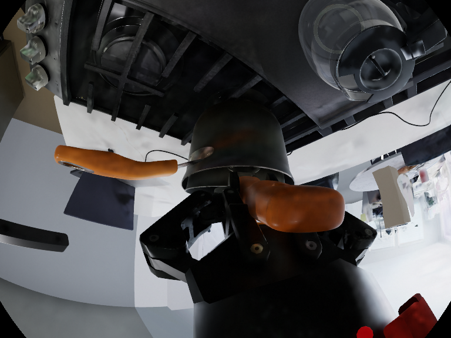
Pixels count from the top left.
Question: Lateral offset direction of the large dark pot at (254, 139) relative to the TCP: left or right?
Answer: right

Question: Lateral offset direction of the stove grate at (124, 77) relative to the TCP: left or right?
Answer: left

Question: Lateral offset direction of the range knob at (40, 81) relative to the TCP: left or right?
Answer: left

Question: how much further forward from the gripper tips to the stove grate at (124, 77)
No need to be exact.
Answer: 11 centimeters

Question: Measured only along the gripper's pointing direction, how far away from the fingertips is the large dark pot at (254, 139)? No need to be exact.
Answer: 8 centimeters

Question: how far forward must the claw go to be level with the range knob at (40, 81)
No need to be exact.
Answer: 9 centimeters

